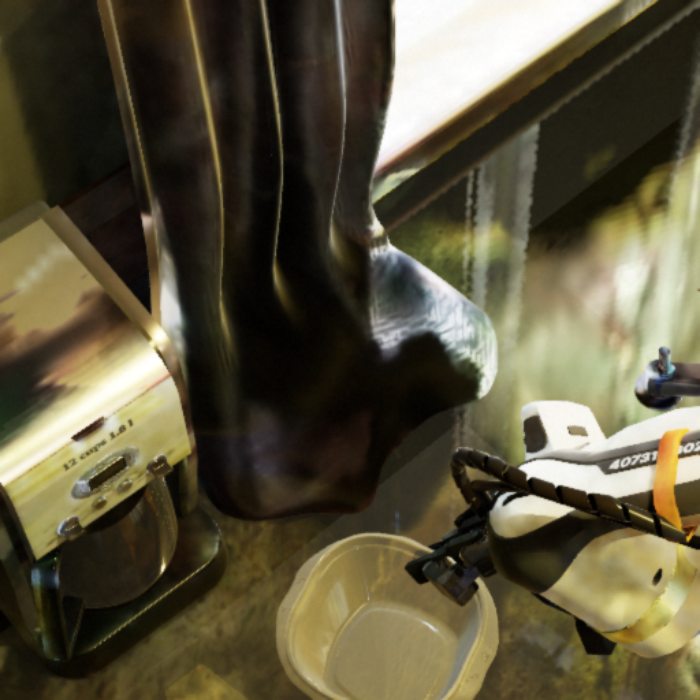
How much distance lies between pixel <69, 368> and pixel <97, 371>, point to point, in meters? Tell me briefly. -> I get 0.02 meters.
In this picture, how far from the camera is pixel <97, 371>, in meters? Tell me briefly. -> Roughly 1.23 meters.
Would pixel <14, 594> be more than 2.7 meters from the camera in this shot? -> No.
Is the camera closer to pixel <62, 651> than to pixel <501, 553>? -> No.
